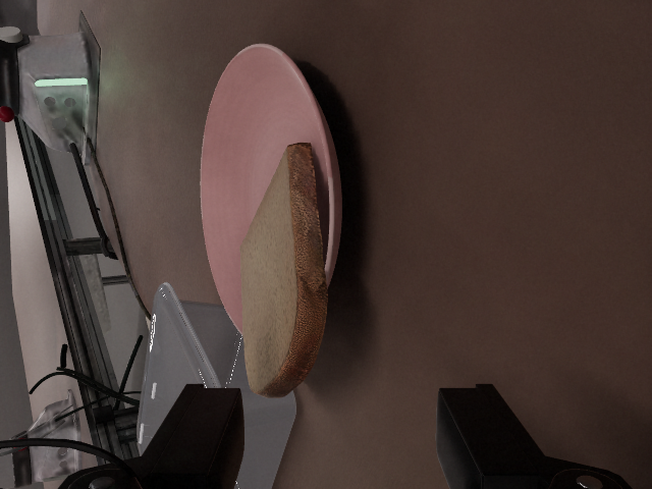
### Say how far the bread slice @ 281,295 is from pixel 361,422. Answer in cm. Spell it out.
nine centimetres

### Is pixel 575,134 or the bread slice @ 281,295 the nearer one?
pixel 575,134

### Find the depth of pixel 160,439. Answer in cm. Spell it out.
thirteen centimetres

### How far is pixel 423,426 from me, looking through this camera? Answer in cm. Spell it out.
thirty-one centimetres

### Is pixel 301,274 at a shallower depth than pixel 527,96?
no

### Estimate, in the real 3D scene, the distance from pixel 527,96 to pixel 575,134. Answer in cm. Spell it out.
three centimetres

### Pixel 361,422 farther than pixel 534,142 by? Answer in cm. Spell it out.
twelve centimetres

